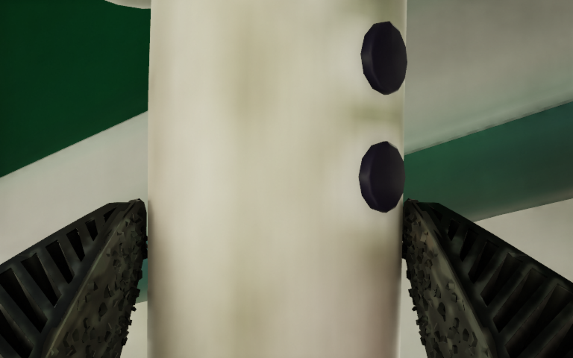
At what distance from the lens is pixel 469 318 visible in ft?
0.23

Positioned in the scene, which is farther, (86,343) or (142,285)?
(142,285)

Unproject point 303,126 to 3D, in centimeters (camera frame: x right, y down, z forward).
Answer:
(0.2, -0.7, 7.5)

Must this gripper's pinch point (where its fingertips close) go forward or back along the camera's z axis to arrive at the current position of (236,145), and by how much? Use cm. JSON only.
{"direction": "back", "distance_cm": 2.1}

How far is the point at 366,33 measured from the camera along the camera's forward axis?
0.255 ft

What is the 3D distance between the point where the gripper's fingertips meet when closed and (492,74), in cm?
10.9

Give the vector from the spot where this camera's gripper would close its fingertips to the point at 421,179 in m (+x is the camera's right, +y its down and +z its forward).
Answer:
(0.044, -0.004, 0.090)

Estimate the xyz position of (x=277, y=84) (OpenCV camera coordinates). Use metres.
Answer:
(-0.001, -0.012, 0.074)

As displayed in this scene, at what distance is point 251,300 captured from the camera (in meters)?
0.07

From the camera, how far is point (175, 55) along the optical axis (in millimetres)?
80

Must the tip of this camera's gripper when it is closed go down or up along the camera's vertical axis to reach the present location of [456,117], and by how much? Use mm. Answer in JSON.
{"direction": "up", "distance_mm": 23}

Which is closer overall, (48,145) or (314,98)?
(314,98)

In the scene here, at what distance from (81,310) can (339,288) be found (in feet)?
0.10

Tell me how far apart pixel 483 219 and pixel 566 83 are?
44mm

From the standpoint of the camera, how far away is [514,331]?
0.217ft

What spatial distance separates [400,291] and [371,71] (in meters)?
0.03

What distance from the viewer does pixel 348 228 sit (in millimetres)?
77

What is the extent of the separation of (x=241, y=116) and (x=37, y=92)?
24.7 cm

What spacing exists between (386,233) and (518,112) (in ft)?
0.36

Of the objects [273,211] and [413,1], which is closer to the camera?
[273,211]

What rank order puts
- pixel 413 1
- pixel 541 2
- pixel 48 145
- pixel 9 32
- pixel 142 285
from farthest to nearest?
pixel 9 32 > pixel 48 145 > pixel 142 285 > pixel 413 1 > pixel 541 2

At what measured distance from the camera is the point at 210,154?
0.08 meters

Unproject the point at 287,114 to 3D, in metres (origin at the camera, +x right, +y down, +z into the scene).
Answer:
(0.000, -0.008, 0.074)

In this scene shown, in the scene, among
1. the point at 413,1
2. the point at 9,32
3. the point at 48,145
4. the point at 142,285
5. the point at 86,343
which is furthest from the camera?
the point at 9,32

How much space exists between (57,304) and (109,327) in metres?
0.01

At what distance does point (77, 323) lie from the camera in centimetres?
7.1

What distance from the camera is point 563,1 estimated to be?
0.17 m
